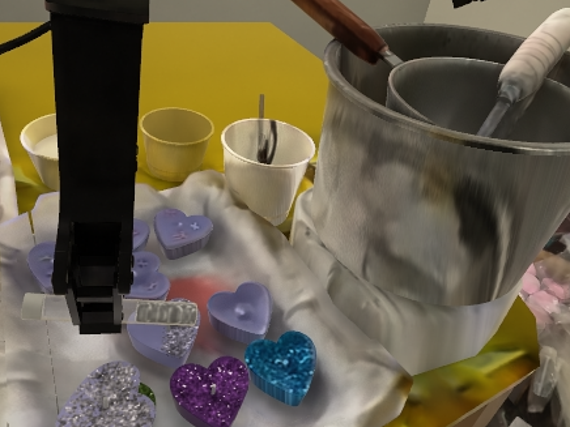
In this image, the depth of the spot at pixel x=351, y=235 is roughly 0.263 m.
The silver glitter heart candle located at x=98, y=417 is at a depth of 0.210 m.
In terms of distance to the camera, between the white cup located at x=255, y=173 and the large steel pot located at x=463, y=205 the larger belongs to the white cup.
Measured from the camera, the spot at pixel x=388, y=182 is 0.229 m away.
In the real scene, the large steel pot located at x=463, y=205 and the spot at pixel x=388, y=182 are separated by 0.033 m, point to point.
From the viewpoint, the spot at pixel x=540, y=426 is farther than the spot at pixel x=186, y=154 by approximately 0.411 m.
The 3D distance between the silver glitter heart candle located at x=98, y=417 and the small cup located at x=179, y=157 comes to 0.210 m.
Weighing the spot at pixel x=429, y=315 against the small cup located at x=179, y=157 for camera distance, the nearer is the spot at pixel x=429, y=315.
